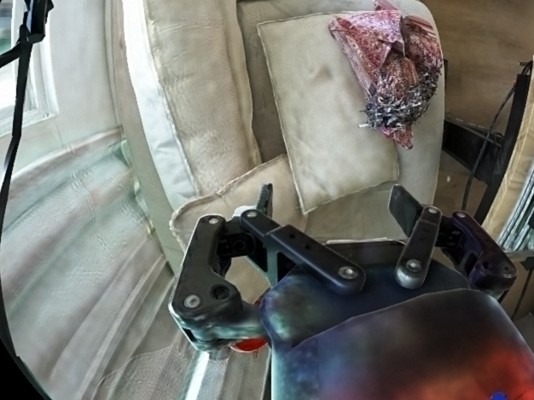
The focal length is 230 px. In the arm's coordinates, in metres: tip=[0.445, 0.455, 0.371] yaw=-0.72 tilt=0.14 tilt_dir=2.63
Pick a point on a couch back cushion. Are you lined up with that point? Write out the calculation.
Couch back cushion: pixel (170, 53)
Where the gripper would land: (322, 106)
Gap right in the image ≈ -0.302 m
Gap up in the image ≈ 0.134 m
Image right, in the arm's axes = (cos(yaw), sin(yaw)) = (cos(-0.72), sin(-0.72)) = (0.752, -0.659)
Image up, in the arm's axes = (-sin(yaw), cos(yaw)) = (0.659, 0.752)
Move = gap right * image right + gap up * image up = -0.302 * (0.752, -0.659) + 0.134 * (0.659, 0.752) = (-0.139, 0.300) m
New position = tip + move = (0.445, 0.455) + (-0.139, 0.300) = (0.306, 0.755) m
Length of the move = sqrt((-0.139)^2 + 0.300^2) = 0.331 m
Lined up (within 0.02 m)? 0.331 >= 0.02, so no
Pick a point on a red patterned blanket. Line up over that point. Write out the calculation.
Red patterned blanket: pixel (374, 55)
Where the gripper would land: (322, 106)
Gap right in the image ≈ 0.106 m
Gap up in the image ≈ 0.138 m
Image right, in the arm's axes = (cos(yaw), sin(yaw)) = (cos(-0.72), sin(-0.72)) = (0.752, -0.659)
Image up, in the arm's axes = (-sin(yaw), cos(yaw)) = (0.659, 0.752)
Move = gap right * image right + gap up * image up = 0.106 * (0.752, -0.659) + 0.138 * (0.659, 0.752) = (0.171, 0.034) m
New position = tip + move = (0.445, 0.455) + (0.171, 0.034) = (0.616, 0.489) m
Length of the move = sqrt(0.171^2 + 0.034^2) = 0.174 m
Lined up to begin with (within 0.02 m)? 0.174 >= 0.02, so no
